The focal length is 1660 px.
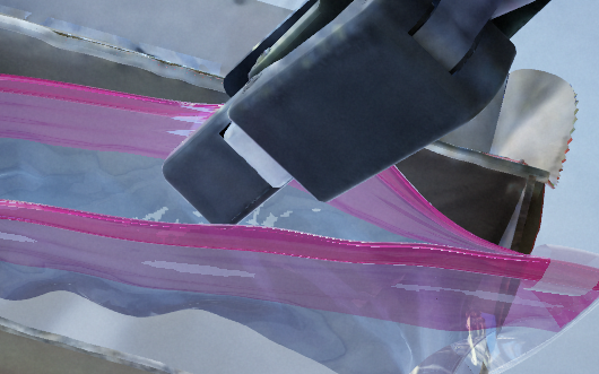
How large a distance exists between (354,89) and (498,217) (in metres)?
0.156

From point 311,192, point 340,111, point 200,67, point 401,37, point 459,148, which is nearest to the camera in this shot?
point 401,37

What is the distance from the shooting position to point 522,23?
328 millimetres

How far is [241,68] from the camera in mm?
402

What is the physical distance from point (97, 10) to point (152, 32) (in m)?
0.019

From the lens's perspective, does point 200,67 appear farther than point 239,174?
Yes

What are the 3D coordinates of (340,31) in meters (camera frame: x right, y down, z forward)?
(0.007, -0.027, 0.289)

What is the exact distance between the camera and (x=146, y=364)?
1.177 feet

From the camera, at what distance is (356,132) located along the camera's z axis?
1.007 ft

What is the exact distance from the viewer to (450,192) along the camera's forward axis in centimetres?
44.4

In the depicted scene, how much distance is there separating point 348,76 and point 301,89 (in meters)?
0.014

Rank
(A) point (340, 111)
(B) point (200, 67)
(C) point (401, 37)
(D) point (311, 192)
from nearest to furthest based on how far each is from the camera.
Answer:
(C) point (401, 37) < (A) point (340, 111) < (D) point (311, 192) < (B) point (200, 67)

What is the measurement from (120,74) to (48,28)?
2.3 cm

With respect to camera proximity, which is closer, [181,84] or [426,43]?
[426,43]

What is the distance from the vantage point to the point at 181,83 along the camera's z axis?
442 millimetres

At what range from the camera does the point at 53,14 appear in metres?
0.544

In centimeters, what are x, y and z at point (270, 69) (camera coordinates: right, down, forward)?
(-0.6, -2.3, 32.2)

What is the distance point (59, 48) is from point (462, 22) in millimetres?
177

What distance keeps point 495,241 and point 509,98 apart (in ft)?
0.293

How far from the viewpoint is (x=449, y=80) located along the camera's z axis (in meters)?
0.285

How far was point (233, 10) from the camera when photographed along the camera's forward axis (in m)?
0.541

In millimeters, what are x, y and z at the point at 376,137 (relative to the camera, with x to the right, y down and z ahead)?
(14, -9, 305)

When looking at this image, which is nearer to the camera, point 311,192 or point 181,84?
point 311,192
